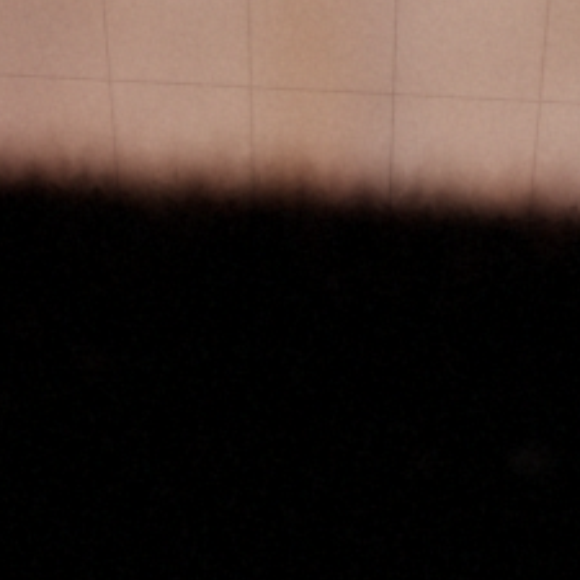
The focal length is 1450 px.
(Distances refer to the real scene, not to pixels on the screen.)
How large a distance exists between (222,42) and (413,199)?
443mm

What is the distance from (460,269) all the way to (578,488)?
56.0cm

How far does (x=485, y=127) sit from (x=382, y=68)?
20.9cm

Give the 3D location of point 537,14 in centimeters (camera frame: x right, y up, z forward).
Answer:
(41.3, 46.0, 242.4)

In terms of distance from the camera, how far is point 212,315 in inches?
110.85

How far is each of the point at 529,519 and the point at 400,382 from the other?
422mm

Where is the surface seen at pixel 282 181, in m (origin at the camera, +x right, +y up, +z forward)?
(-0.014, 0.197, 2.647)

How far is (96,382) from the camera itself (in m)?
2.935

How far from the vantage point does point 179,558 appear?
3147 mm

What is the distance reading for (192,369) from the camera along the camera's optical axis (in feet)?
9.473

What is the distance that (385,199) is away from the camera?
8.654 feet

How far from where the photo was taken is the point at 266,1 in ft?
8.125

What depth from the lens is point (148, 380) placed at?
2.914 metres

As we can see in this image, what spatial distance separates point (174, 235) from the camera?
8.976 feet

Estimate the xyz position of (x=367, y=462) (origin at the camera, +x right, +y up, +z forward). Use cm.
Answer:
(15.8, -35.2, 294.8)

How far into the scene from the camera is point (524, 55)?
2.463 metres
